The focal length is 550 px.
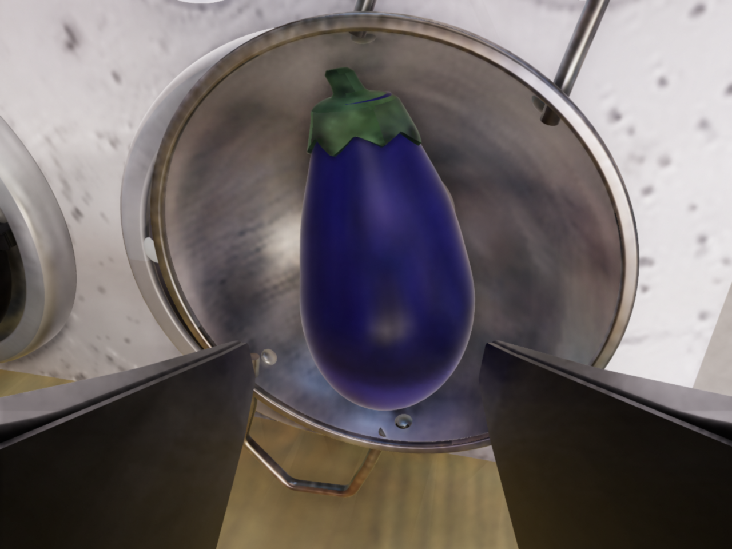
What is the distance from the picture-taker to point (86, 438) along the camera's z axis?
0.05 metres

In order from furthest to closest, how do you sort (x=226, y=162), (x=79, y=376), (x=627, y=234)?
(x=79, y=376) > (x=226, y=162) > (x=627, y=234)

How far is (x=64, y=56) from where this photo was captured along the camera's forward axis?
0.534ft

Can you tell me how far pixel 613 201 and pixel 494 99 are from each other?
3.0cm

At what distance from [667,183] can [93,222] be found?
179 mm

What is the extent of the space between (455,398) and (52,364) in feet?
0.62

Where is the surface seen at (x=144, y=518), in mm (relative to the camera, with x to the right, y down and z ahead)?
(-25, 27, 61)

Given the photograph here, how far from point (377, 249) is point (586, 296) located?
0.04 m

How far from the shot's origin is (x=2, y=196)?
180 mm

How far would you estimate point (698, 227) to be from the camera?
5.56 inches

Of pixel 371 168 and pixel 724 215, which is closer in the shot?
pixel 371 168

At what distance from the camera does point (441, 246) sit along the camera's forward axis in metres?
0.10

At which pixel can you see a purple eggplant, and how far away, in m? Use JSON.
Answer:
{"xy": [368, 190], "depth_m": 0.100}

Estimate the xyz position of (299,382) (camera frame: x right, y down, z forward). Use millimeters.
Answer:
(-17, 28, 142)

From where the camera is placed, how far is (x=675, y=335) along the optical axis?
0.16m

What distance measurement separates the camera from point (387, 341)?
0.11 meters

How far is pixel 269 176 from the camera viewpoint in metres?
0.13

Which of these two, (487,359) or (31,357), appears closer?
(487,359)
